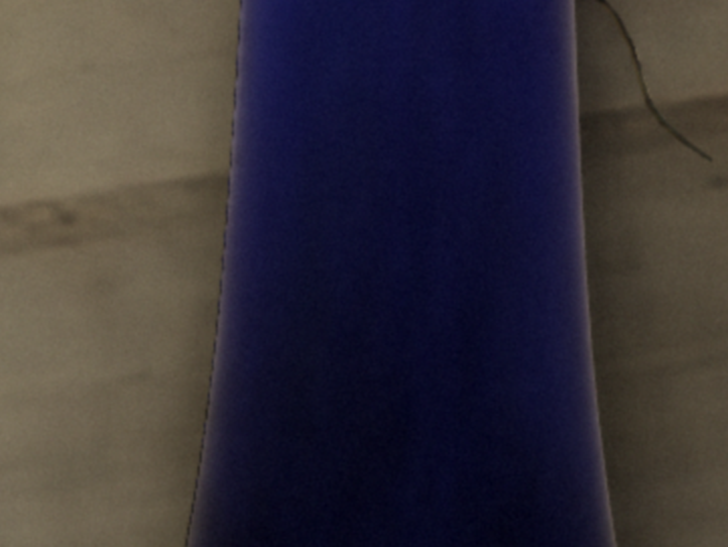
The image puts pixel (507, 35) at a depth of 9.0 cm.
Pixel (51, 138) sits 12.8 cm from the camera.
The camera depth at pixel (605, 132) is 12.2 cm.
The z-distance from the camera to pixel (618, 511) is 10.9 cm.
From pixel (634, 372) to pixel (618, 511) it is 1.5 cm.
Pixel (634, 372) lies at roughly 11.4 cm from the camera.
